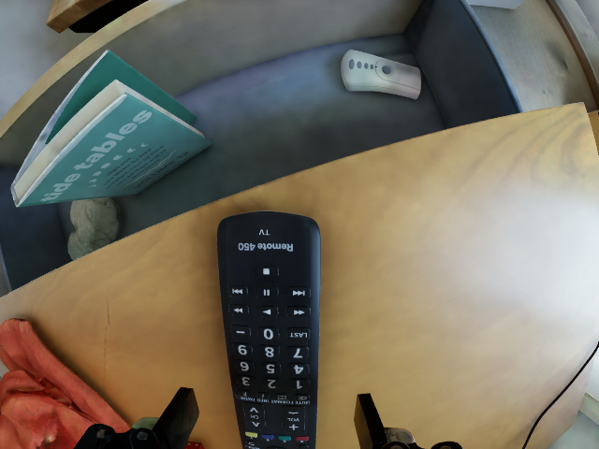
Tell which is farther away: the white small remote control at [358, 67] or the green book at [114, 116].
white small remote control
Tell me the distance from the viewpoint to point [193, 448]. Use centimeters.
14.9
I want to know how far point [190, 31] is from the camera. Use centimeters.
23.2
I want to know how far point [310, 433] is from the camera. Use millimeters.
127
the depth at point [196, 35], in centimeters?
24.3
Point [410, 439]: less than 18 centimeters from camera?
Yes.
